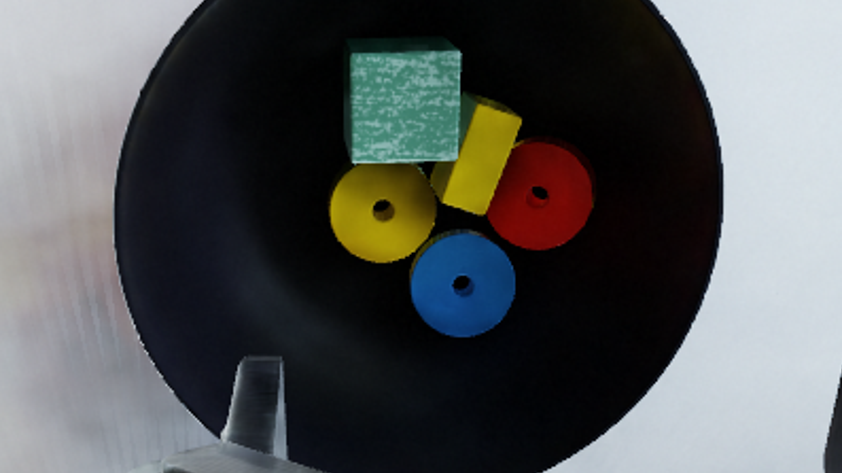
need width of the blue wheel at pixel x=480, y=314
Give it in centimeters. Number only. 3.5
What depth would a depth sensor at the camera report for the green block at pixel x=425, y=94 (centimeters)? Number only. 31.0
Across, is the green block at pixel x=425, y=94 bigger than 2 cm? Reply YES or NO. YES
How far into the scene is the yellow block at pixel x=471, y=179, counting from the camera (centimeters)? Number only. 32.6
